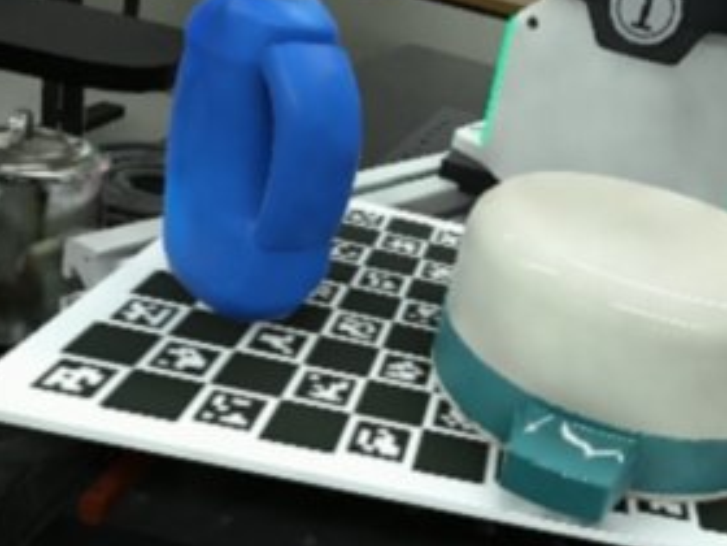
estimated depth of the checkered calibration board near (123,347)	278 mm
farther of the blue bottle near (276,100) and the spot at (372,110)	the spot at (372,110)
the checkered calibration board near (123,347) to the spot at (372,110) dist	563 mm
camera-to-spot at (206,292) distance	299 mm
the spot at (466,391) depth (from camera)	261 mm
estimated depth of the spot at (437,406)	268 mm
farther object (the spot at (157,61) | the spot at (588,191))	the spot at (157,61)
viewer distance to the spot at (258,367)	276 mm
